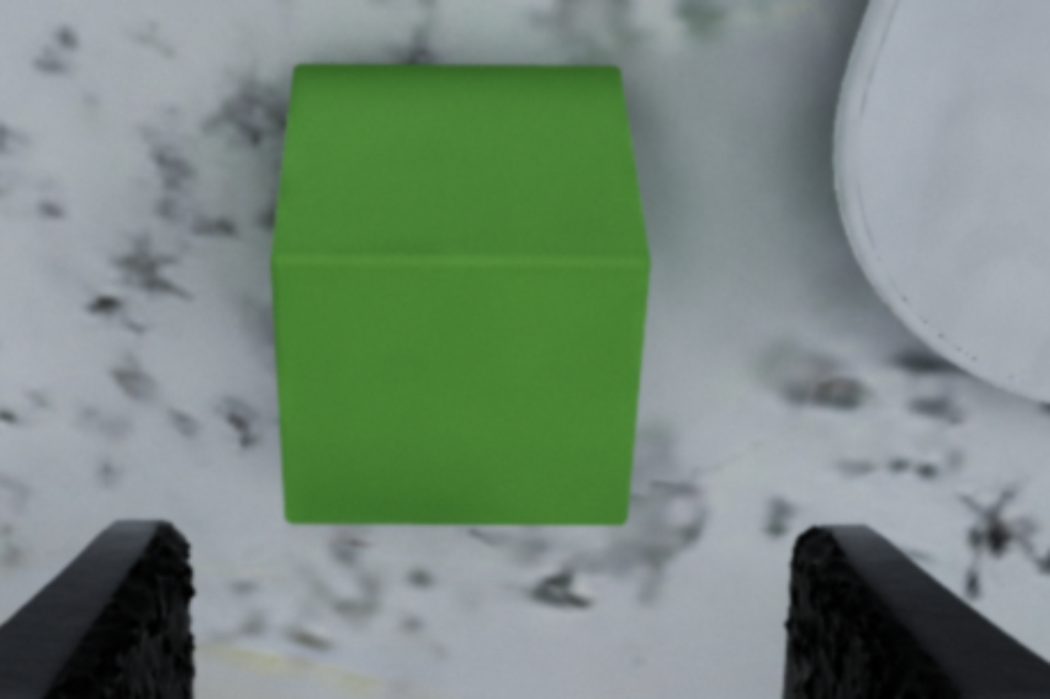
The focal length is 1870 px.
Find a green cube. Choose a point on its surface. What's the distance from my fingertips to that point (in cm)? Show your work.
Where the fingertips would meet: at (486, 647), depth ≈ 14.4 cm
Green cube: at (528, 305), depth ≈ 16.5 cm
Forward = object depth - fingertip depth = 16.5 - 14.4 = 2.1 cm
Right of the fingertips ≈ 0.4 cm
Down from the fingertips ≈ -2.5 cm
Straight-line distance = √(forward² + right² + down²) = √(2.1² + 0.4² + (-2.5)²) = 3.3 cm
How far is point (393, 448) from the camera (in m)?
0.175
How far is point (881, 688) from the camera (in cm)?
11.4
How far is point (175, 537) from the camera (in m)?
0.135
